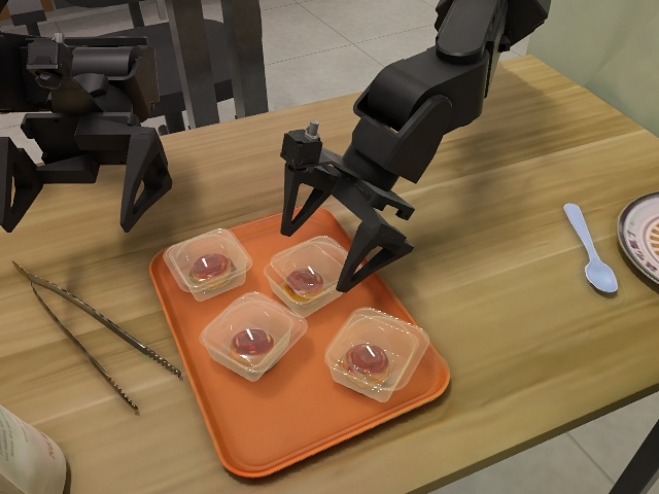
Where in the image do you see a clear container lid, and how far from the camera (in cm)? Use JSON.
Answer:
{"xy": [317, 265], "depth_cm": 58.3}

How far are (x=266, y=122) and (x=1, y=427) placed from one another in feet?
1.89

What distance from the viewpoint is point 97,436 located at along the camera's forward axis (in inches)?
19.69

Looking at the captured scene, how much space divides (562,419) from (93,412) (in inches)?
16.00

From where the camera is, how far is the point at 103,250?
26.43 inches

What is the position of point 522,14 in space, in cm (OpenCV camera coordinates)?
(20.8, -25.0, 63.8)

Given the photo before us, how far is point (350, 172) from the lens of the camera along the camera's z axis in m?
0.53

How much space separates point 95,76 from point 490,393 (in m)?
0.46

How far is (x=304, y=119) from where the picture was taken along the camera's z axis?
34.52 inches

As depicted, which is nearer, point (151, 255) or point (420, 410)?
point (420, 410)

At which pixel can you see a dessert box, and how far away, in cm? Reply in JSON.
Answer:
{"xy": [238, 369], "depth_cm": 53.0}

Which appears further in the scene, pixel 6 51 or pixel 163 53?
pixel 163 53

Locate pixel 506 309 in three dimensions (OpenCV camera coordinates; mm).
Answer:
(179, 63, 599)

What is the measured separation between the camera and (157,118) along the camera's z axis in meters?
2.33

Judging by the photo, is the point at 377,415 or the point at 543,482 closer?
the point at 377,415

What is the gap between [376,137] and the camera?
0.53 m

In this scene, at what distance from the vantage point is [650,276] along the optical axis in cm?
60.9

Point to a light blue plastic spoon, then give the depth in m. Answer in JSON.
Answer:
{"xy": [599, 277], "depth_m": 0.626}

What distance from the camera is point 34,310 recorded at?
606 mm

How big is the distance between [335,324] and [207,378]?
13.2 cm
